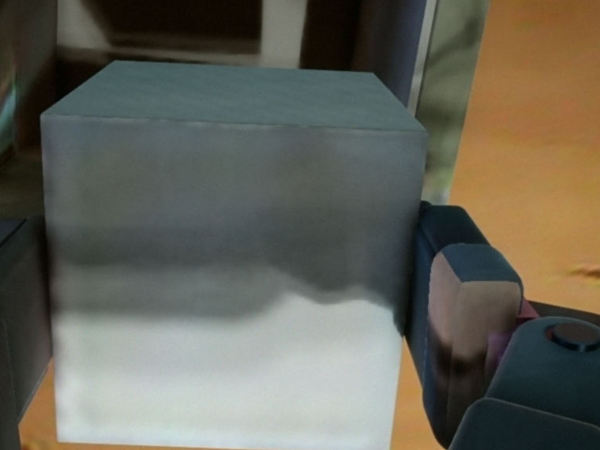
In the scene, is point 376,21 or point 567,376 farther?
point 376,21

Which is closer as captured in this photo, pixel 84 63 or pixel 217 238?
pixel 217 238

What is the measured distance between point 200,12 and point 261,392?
0.212 metres

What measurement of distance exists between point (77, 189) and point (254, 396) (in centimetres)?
4.6

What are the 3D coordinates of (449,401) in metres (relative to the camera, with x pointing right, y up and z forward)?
(0.019, -0.022, 0.094)

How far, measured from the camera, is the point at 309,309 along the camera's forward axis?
0.121 metres

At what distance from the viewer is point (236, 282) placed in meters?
0.119

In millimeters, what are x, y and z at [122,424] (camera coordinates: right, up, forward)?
(-31, -35, 127)

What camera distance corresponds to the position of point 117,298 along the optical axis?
0.389 feet

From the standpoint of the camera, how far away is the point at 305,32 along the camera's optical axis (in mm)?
305

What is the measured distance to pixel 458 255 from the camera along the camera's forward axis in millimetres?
93

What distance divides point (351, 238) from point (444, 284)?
0.028 metres

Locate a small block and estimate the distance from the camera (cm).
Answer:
[267,298], 12.0 cm

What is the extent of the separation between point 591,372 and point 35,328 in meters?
0.079

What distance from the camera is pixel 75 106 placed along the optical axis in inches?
4.48

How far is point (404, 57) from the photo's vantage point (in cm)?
20.4

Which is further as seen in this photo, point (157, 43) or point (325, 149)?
point (157, 43)

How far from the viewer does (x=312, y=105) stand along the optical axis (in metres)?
0.126
